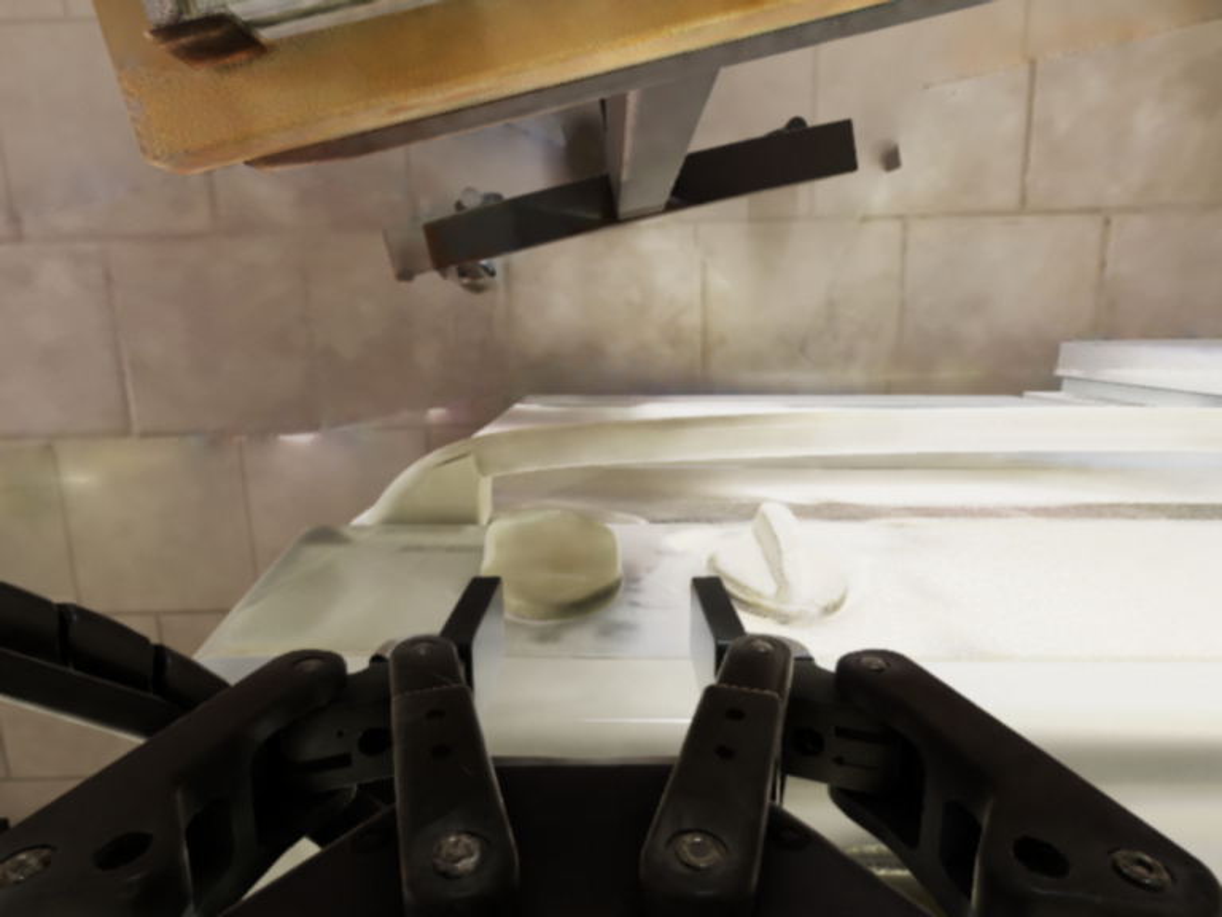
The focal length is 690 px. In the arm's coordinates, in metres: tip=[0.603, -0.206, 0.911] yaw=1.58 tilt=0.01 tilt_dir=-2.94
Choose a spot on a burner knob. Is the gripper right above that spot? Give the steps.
Burner knob: pixel (576, 581)
Spot straight below the gripper: (609, 378)
Gap right in the picture ≈ -0.010 m
Gap up in the picture ≈ -0.022 m
Picture right, in the arm's axes = (cos(yaw), sin(yaw)) = (cos(1.58), sin(1.58)) = (-0.009, 1.000)
Picture up, in the arm's axes = (-sin(yaw), cos(yaw)) = (-1.000, -0.009)
Move = gap right × picture right + gap up × picture up = -0.010 × (-0.009, 1.000) + (-0.022) × (-1.000, -0.009) = (0.022, -0.010) m
Goal = tip + move = (0.603, -0.206) + (0.022, -0.010) = (0.625, -0.216) m
Distance to move = √(0.022² + (-0.010)²) = 0.024 m
Lined up (within 0.02 m)? 0.024 ≥ 0.02, so no
